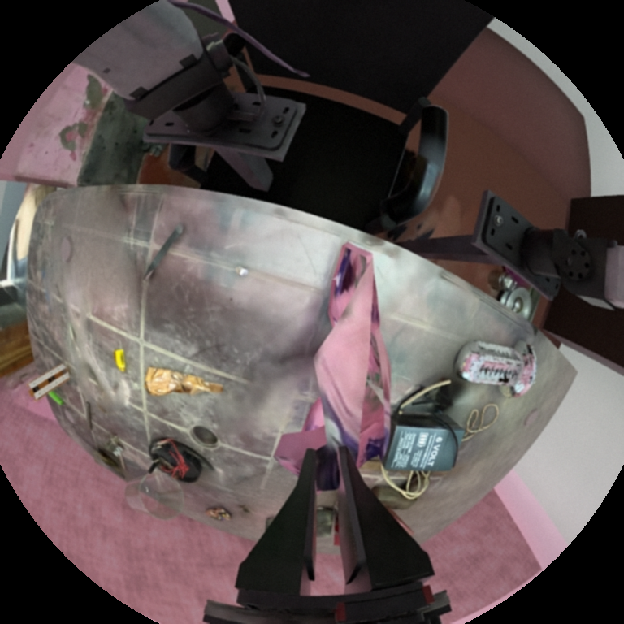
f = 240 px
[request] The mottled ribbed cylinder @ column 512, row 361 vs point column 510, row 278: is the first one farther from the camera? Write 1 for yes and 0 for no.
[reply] 0
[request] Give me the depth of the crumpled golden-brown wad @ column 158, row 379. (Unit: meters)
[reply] 0.291 meters
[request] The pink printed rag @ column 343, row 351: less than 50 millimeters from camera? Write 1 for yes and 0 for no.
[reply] 0
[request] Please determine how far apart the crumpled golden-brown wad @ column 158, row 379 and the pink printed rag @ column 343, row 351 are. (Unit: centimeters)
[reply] 30.3 centimeters
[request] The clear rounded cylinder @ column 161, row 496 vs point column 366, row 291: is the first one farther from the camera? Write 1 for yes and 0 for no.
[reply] 1
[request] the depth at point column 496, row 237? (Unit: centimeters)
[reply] 22.7 centimeters
